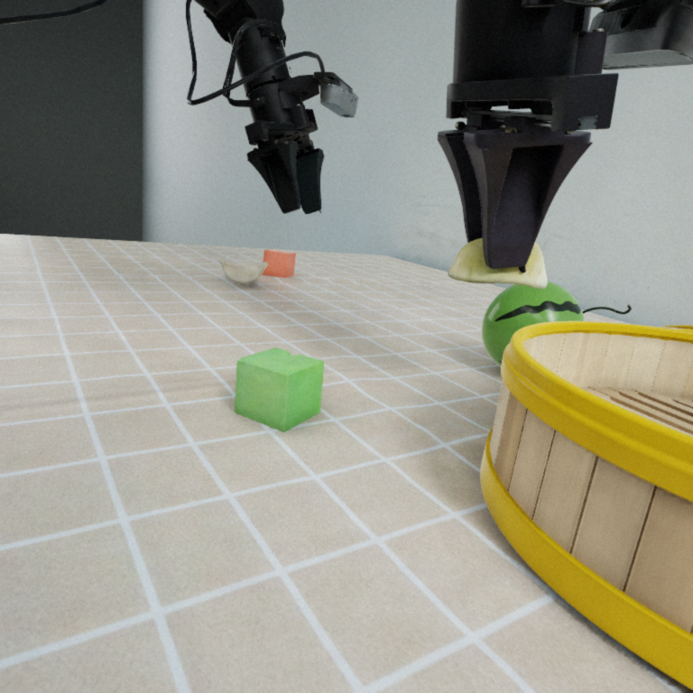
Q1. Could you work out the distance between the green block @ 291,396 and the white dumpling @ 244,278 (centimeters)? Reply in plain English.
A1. Roughly 38.2cm.

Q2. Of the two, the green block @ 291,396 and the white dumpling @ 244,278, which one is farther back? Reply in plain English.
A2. The more distant is the white dumpling.

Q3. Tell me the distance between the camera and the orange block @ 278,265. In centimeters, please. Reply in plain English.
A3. I'd estimate 70.3cm.

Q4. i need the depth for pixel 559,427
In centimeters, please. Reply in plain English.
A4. Its depth is about 17.0cm.

